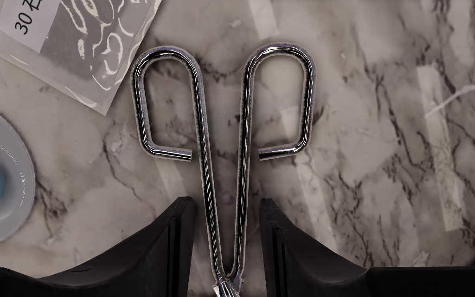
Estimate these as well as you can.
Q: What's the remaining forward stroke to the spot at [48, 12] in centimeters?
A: 4.3
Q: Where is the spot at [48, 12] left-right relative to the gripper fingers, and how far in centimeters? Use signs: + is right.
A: -6.8
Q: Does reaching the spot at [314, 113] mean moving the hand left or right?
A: right
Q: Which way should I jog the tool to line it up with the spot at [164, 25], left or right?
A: left
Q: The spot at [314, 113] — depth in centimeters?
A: 14.5
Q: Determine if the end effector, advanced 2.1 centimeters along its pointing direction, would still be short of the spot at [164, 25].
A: Yes
